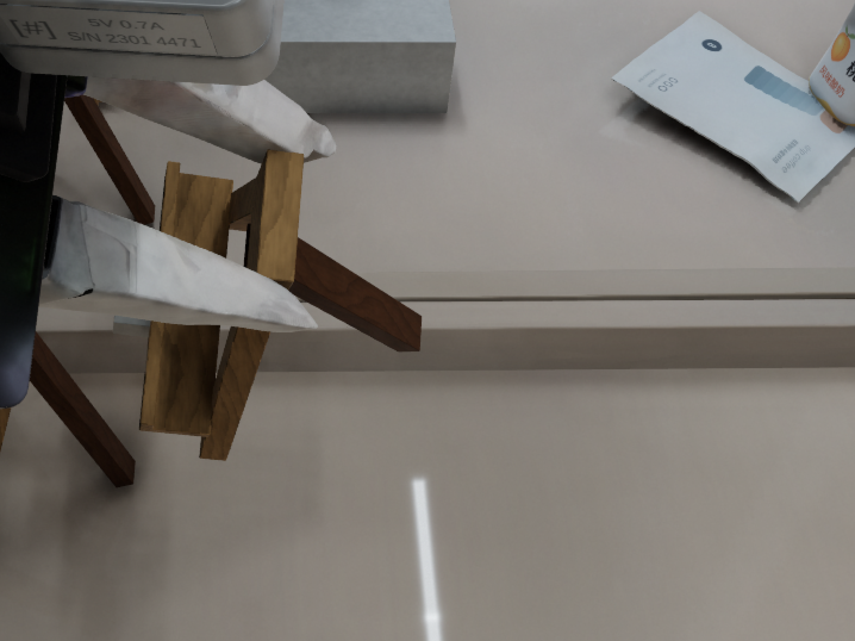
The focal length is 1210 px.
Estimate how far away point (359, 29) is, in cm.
63.1
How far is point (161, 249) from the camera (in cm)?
25.4
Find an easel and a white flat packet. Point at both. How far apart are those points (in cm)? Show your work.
Easel: pixel (278, 248), depth ~ 28.6 cm
White flat packet: pixel (786, 137), depth ~ 63.7 cm
Difference across the image ~ 27.0 cm
Depth difference = 63.7 - 28.6 = 35.1 cm
Distance = sqrt(difference across the image**2 + depth difference**2) = sqrt(27.0**2 + 35.1**2) = 44.3 cm
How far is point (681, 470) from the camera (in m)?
0.520
